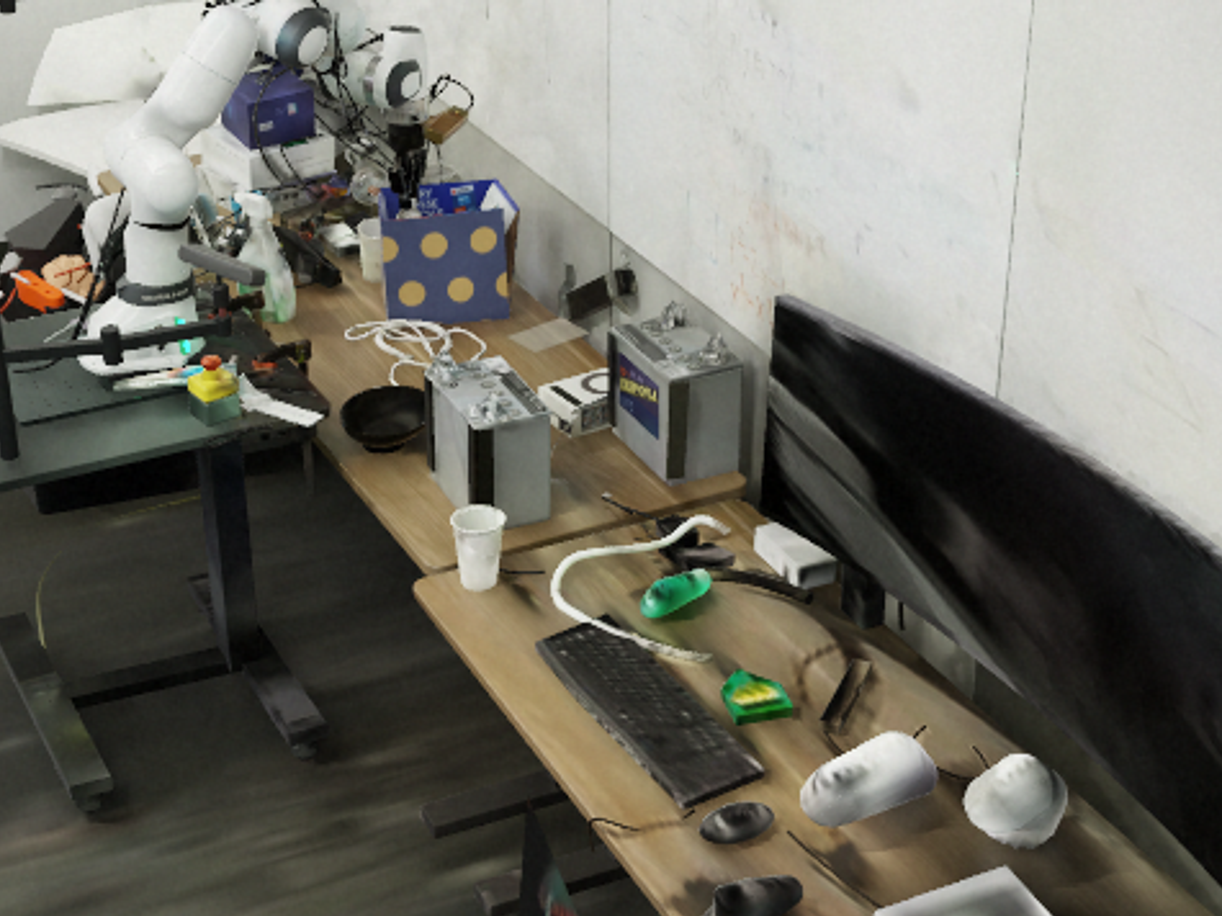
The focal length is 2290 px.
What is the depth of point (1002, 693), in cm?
336.8
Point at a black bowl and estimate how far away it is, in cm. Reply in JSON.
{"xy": [358, 415], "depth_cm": 408.0}
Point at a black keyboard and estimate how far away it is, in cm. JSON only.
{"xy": [587, 672], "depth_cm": 336.5}
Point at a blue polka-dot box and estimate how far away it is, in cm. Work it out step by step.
Pixel: (461, 281)
Edge pixels: (447, 182), (453, 323)
Span in pixels = sqrt((453 - 447)^2 + (323 - 182)^2) = 141 px
Actual span: about 28.5 cm
Distance = focal length * actual span / span in pixels = 2290 * 28.5 / 141 = 462.9 cm
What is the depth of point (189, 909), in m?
3.880
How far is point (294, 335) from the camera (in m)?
4.466
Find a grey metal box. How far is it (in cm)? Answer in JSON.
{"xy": [490, 454], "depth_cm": 369.1}
